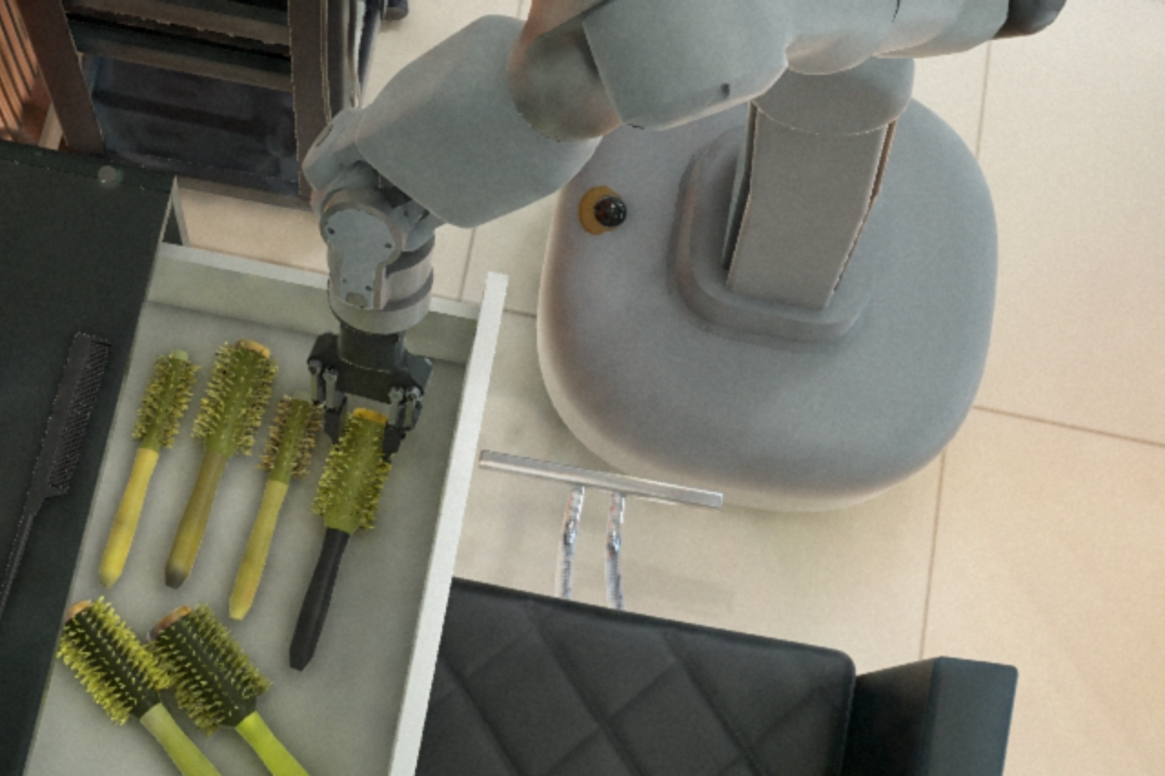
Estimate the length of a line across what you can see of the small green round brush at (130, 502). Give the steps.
Physical span ≈ 20.1 cm
Edges: (103, 586), (181, 351)
Span in pixels = √((181 − 103)² + (586 − 351)²) = 248 px
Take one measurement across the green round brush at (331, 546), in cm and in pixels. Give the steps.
Physical span ≈ 21.2 cm
Edges: (291, 668), (377, 411)
Span in pixels = √((377 − 291)² + (668 − 411)²) = 271 px
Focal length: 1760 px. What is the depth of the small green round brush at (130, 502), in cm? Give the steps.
Distance from the camera = focal length × physical span / span in pixels = 1760 × 20.1 / 248 = 142.6 cm
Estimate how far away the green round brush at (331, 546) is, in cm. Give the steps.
Distance from the camera = focal length × physical span / span in pixels = 1760 × 21.2 / 271 = 137.7 cm
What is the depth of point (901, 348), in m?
2.130
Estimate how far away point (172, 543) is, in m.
1.394
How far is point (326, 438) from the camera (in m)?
1.449
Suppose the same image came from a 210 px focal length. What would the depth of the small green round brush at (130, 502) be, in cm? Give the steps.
Distance from the camera = focal length × physical span / span in pixels = 210 × 20.1 / 248 = 17.0 cm
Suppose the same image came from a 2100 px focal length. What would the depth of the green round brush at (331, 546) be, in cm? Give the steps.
Distance from the camera = focal length × physical span / span in pixels = 2100 × 21.2 / 271 = 164.3 cm
